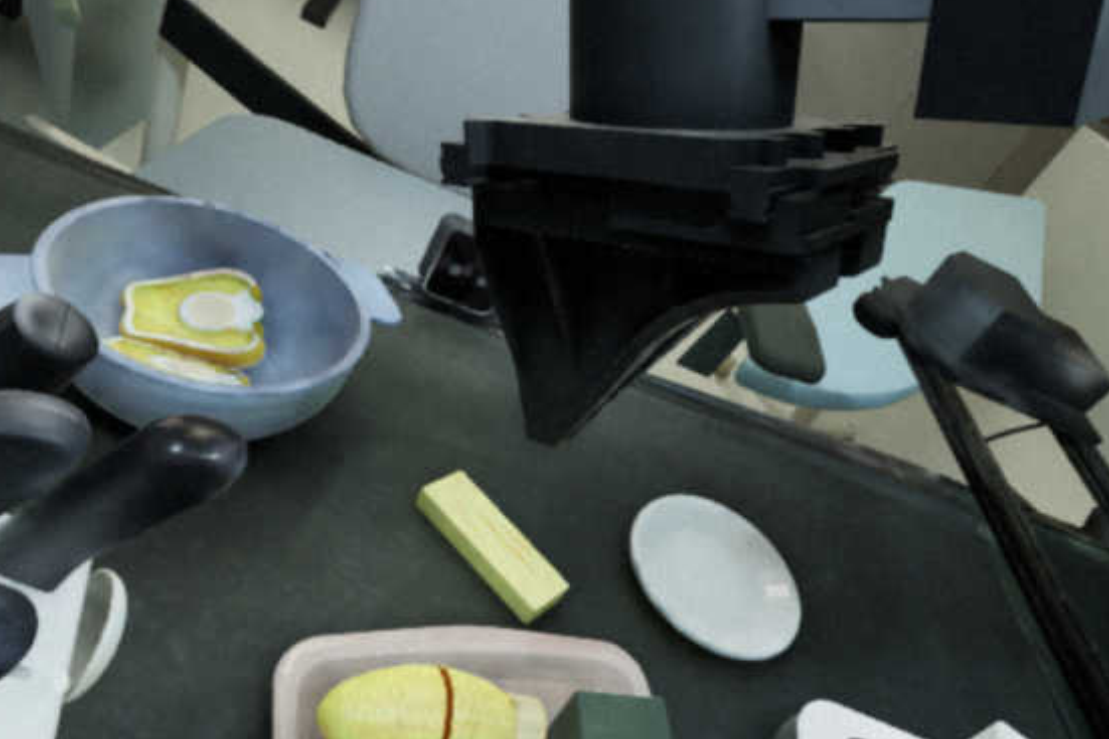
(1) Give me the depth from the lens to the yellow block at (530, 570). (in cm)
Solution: 37.4 centimetres.
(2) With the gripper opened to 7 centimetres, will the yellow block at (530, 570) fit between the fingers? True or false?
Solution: True.
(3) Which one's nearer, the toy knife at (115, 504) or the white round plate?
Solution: The toy knife.
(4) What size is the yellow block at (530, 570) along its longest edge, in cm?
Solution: 7.7 centimetres.
